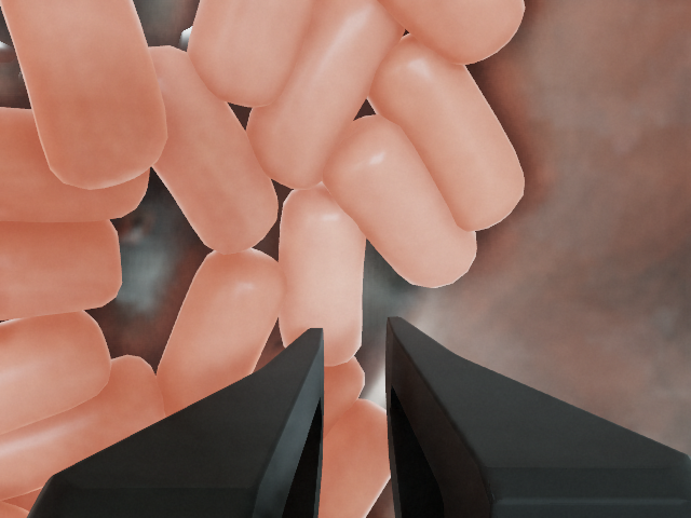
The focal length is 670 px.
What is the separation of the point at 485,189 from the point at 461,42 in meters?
0.03

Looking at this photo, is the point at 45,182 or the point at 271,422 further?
the point at 45,182

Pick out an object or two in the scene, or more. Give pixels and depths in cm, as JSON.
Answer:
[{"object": "pink sausage", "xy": [479, 152], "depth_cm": 12.6}]

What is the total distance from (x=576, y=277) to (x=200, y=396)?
79mm

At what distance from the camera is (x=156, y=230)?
13.5cm

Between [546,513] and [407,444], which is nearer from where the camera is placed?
[546,513]

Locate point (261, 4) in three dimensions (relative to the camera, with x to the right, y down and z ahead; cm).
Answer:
(-1.3, -4.1, 10.8)

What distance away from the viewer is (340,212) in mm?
130

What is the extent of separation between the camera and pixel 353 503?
0.14 m

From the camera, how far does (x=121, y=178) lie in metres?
0.10

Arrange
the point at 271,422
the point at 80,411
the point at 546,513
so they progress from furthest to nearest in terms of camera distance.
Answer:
the point at 80,411 → the point at 271,422 → the point at 546,513

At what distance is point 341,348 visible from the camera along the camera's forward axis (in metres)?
0.14

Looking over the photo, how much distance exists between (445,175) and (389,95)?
19 millimetres

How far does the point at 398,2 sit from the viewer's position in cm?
11.2

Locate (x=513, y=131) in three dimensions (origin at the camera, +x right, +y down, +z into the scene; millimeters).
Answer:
(34, -26, 137)

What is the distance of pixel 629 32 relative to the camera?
11.3cm

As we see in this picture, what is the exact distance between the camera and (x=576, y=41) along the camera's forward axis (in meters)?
0.12

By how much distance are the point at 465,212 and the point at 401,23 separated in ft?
0.12
